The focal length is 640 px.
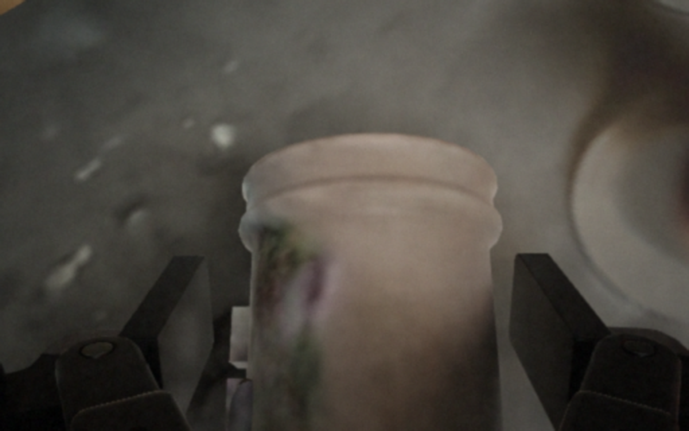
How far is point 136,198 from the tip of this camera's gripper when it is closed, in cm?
7.0

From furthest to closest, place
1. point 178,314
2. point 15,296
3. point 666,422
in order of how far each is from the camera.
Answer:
point 15,296, point 178,314, point 666,422

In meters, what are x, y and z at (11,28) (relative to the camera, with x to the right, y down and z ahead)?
(-0.101, -0.056, 0.194)

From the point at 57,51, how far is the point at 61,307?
0.256ft

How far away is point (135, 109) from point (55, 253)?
0.046 meters

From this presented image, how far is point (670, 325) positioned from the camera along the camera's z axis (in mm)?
164

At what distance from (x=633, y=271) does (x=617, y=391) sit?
9.4 cm

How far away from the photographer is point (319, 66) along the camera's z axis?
0.190 m

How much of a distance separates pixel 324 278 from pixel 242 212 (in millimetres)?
65

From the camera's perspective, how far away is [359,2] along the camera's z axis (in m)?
0.198

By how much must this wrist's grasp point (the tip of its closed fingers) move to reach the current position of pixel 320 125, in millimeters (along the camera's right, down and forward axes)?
(-10, -42, 36)

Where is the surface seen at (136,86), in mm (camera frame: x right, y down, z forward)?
(-61, -37, 188)

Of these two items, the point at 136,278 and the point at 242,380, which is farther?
the point at 136,278

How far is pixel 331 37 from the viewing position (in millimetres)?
193

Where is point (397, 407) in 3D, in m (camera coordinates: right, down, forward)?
(0.009, 0.032, 0.106)

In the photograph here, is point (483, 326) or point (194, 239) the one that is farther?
point (194, 239)

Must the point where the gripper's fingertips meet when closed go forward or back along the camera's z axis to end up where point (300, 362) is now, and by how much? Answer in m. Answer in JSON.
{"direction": "back", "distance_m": 0.035}

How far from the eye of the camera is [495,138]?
0.182 metres

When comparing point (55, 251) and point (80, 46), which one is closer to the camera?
point (55, 251)

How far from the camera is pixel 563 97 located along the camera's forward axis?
186 millimetres

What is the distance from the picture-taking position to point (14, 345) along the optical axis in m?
0.162

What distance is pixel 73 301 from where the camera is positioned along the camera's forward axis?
166mm

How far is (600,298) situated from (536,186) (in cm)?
3.4

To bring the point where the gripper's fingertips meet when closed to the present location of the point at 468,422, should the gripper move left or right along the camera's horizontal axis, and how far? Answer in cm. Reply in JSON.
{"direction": "right", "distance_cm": 1.8}

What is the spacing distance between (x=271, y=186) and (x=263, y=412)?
43mm

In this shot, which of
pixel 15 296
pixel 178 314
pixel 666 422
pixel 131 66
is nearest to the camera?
pixel 666 422

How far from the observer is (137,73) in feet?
0.620
